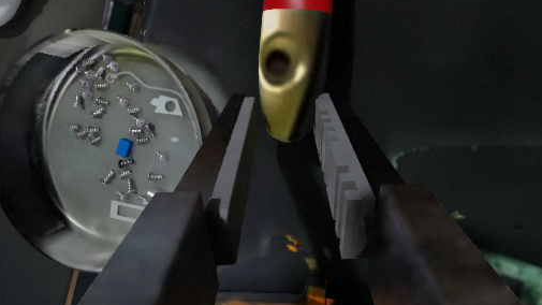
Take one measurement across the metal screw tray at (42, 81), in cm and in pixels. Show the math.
Physical size: about 8.8 cm
Edges: (9, 220), (158, 53)
Size in the image = sqrt((158 - 9)^2 + (220 - 53)^2) = 224 px
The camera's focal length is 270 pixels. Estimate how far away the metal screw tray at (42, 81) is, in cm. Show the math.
Depth = focal length * physical size / size in the image = 270 * 8.8 / 224 = 10.6 cm
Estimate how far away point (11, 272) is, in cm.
13.1
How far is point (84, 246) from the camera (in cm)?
11.2
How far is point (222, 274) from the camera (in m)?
0.114
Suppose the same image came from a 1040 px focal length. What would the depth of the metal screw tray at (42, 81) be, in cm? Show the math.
Depth = focal length * physical size / size in the image = 1040 * 8.8 / 224 = 40.9 cm
